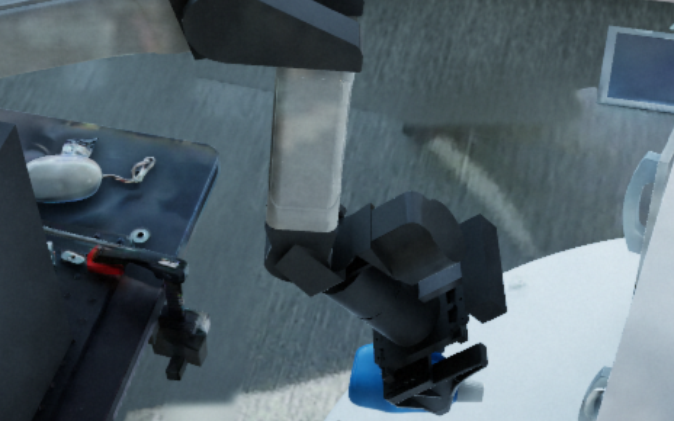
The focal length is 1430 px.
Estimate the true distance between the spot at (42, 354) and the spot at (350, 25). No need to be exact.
0.5 meters
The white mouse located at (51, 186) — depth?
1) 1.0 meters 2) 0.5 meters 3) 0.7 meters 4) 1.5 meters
4) 1.5 meters
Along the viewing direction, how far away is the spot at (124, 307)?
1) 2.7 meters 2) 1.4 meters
2) 1.4 meters
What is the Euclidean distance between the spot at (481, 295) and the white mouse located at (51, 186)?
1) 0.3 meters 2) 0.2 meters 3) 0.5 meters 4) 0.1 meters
3) 0.5 meters
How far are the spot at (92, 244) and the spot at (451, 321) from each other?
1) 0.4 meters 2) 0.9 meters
1) 0.4 meters
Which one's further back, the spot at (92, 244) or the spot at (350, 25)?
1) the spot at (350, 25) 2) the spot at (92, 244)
2) the spot at (92, 244)
